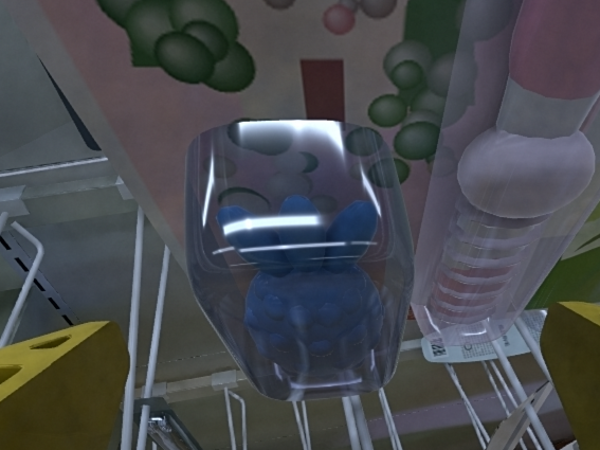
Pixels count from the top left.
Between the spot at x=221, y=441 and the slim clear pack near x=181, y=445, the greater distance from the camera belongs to the spot at x=221, y=441.
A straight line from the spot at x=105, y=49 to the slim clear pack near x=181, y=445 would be 11.2 in long.
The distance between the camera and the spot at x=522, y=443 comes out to 20.1 in.
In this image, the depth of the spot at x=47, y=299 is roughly 17.3 in.
